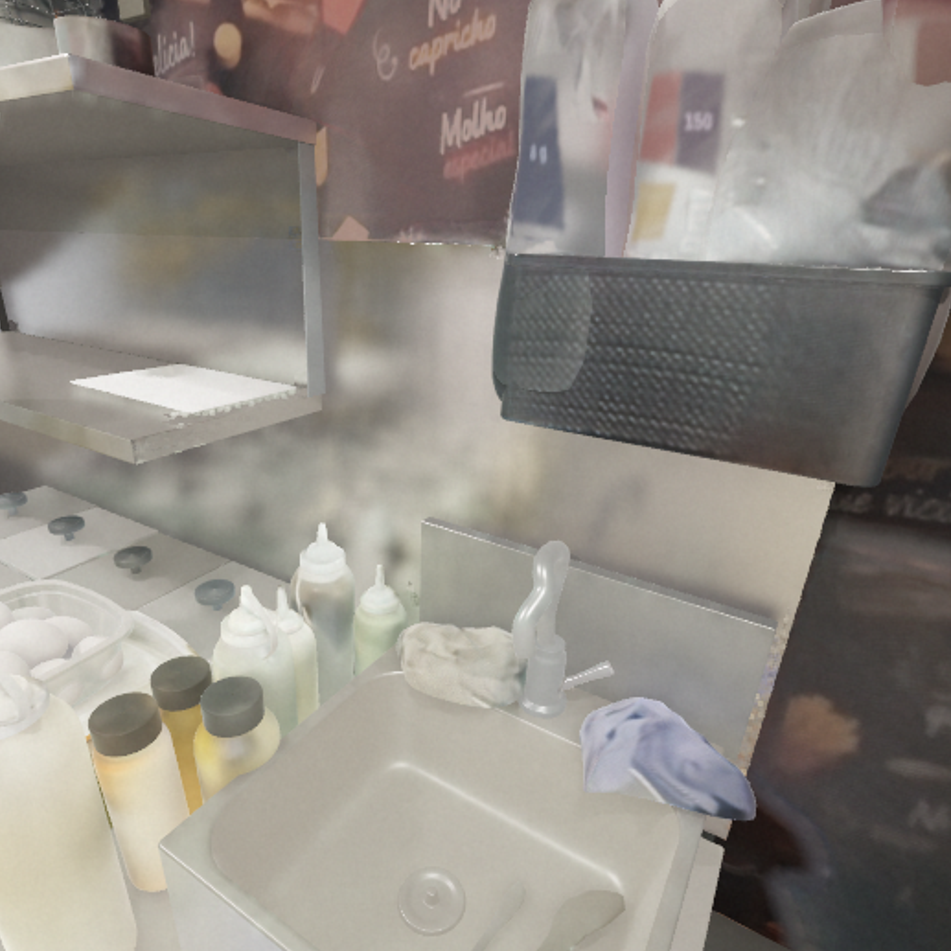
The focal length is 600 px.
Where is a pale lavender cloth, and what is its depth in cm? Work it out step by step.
Location: (630, 755)
Endpoints: (662, 801), (678, 715)
Apparent span = √((678 - 662)² + (801 - 715)²) = 87 px
Actual span ≈ 7.0 cm
Depth = focal length × actual span / apparent span = 600 × 7.0 / 87 = 48.3 cm
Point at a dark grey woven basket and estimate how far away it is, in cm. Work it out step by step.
Location: (819, 394)
Endpoints: (723, 461), (732, 263)
Apparent span = √((732 - 723)² + (461 - 263)²) = 198 px
Actual span ≈ 10.8 cm
Depth = focal length × actual span / apparent span = 600 × 10.8 / 198 = 32.7 cm
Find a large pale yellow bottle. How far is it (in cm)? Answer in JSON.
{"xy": [54, 832], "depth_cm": 37.1}
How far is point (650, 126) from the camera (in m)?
0.332
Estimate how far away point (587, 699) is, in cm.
56.5
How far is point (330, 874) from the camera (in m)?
0.503
